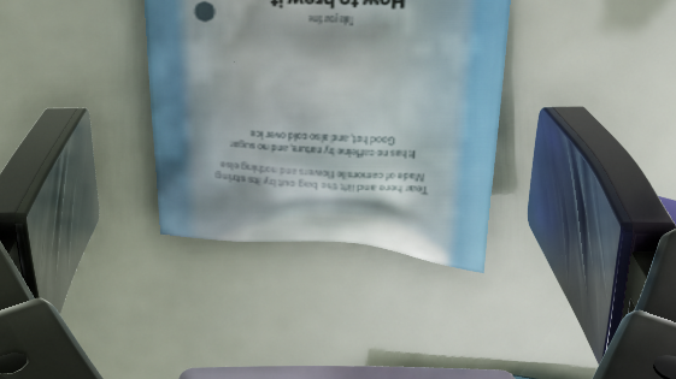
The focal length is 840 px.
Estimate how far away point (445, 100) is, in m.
0.16
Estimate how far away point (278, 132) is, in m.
0.16
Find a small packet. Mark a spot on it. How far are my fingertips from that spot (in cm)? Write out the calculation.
Where the fingertips would meet: at (315, 144), depth ≈ 14.9 cm
Small packet: at (286, 29), depth ≈ 15.2 cm
Ahead = object depth - fingertip depth = 15.2 - 14.9 = 0.3 cm
Right of the fingertips ≈ -0.5 cm
Down from the fingertips ≈ -2.1 cm
Distance = sqrt(ahead^2 + right^2 + down^2) = sqrt(0.3^2 + (-0.5)^2 + (-2.1)^2) = 2.2 cm
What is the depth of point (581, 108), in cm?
13.5
